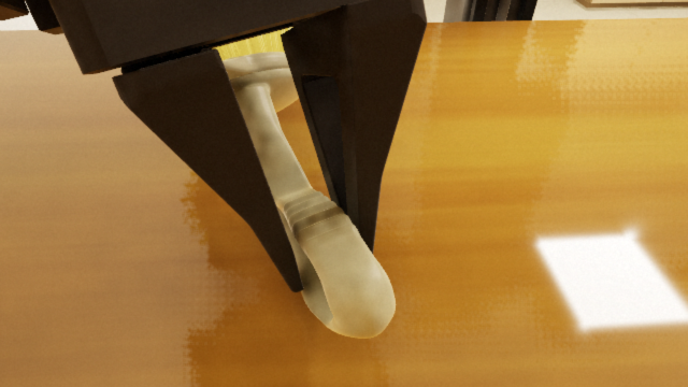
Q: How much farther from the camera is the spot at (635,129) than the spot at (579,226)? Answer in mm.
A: ~56 millimeters
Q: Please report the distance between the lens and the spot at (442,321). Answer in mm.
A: ~150 millimeters
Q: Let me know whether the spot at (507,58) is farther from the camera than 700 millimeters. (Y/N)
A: N
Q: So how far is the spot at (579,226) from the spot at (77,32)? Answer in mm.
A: ~186 millimeters
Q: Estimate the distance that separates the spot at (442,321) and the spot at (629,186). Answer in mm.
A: ~123 millimeters
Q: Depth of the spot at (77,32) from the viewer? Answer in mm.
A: ~76 millimeters
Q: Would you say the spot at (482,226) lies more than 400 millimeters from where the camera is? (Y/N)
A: N
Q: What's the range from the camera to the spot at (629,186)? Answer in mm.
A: ~205 millimeters
